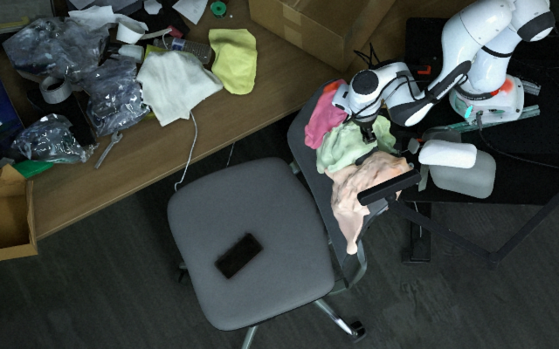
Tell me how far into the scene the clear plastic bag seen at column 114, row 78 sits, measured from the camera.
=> Looks like 15.9 ft.
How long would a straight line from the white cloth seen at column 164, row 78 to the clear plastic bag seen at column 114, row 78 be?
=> Somewhere around 0.5 ft.
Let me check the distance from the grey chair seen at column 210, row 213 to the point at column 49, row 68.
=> They're about 2.2 ft apart.
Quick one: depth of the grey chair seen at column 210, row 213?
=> Looks like 16.3 ft.
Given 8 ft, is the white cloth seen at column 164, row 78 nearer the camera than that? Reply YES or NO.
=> NO
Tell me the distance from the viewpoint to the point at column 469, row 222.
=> Approximately 18.0 ft.
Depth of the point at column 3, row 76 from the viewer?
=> I'd estimate 16.4 ft.
